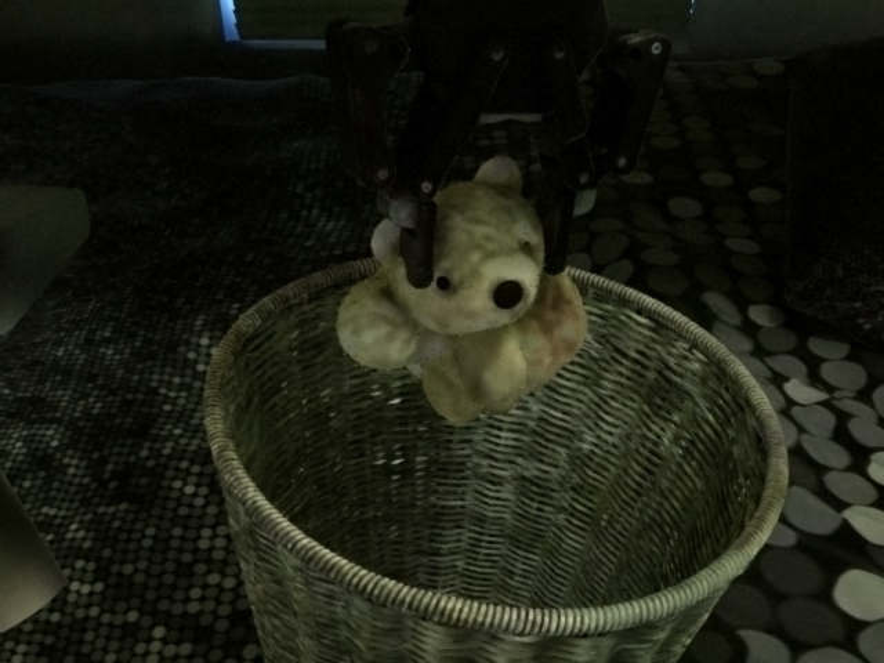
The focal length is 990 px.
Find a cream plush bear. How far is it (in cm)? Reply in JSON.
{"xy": [479, 279], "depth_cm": 39.6}
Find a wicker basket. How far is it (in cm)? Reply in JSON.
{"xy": [310, 587], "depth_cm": 40.2}
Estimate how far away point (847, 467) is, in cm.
82.7
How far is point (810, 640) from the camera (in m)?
0.67
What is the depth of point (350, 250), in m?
1.10
